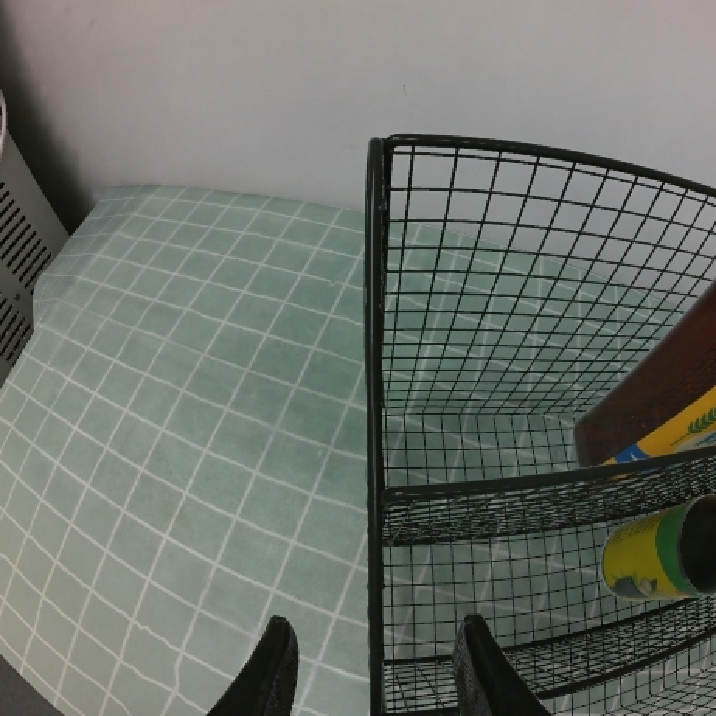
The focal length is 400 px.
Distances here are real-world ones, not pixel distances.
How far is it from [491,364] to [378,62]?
28.9 centimetres

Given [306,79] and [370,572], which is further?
[306,79]

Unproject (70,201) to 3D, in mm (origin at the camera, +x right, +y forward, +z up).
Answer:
(-570, 604, 310)

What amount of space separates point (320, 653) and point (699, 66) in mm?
525

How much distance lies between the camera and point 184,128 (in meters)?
0.405

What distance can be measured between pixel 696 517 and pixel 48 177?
0.978 metres

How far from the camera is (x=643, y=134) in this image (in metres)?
0.242

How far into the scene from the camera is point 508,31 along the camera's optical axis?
0.223m

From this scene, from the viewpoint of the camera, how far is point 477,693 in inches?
2.68

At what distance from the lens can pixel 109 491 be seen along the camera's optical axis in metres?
0.281

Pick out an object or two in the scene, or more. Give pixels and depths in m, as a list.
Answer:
- black wire rack (371, 345): 0.096 m

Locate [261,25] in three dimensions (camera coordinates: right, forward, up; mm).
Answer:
(-93, 275, 311)

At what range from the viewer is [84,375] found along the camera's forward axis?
0.341 metres

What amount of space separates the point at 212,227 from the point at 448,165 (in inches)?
11.00

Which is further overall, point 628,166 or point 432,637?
point 432,637

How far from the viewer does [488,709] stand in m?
0.061

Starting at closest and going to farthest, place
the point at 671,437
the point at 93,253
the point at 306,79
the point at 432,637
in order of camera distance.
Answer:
the point at 671,437
the point at 432,637
the point at 306,79
the point at 93,253

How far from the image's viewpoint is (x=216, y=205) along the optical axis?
0.461 m
